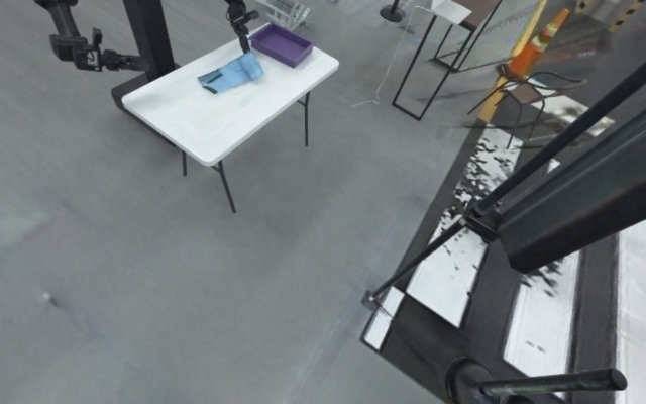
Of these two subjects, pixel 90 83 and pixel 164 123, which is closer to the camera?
pixel 164 123

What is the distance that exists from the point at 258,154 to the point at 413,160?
137.4 centimetres

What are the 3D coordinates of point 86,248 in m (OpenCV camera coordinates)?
(-1.422, 0.282, 1.839)

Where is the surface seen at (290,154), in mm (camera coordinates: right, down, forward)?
(-272, -398, 2539)

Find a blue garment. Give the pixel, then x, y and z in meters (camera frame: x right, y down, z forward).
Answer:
(232, 78), at (-0.517, -0.707, 1.752)

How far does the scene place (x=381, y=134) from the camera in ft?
9.442

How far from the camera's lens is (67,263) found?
1778 millimetres

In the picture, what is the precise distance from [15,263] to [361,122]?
2654 mm

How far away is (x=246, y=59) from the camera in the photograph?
175.2 cm

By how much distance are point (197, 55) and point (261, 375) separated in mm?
2843

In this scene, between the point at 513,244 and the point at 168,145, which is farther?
the point at 168,145

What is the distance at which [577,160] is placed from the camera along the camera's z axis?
2.627 feet

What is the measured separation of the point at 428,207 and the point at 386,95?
1368 millimetres

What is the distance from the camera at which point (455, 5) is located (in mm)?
2393

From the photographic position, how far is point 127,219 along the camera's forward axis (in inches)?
78.05

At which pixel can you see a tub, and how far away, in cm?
[282,40], 205.7 cm

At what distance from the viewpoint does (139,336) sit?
5.434 feet

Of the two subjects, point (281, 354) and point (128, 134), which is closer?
point (281, 354)

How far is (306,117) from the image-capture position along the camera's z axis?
93.40 inches
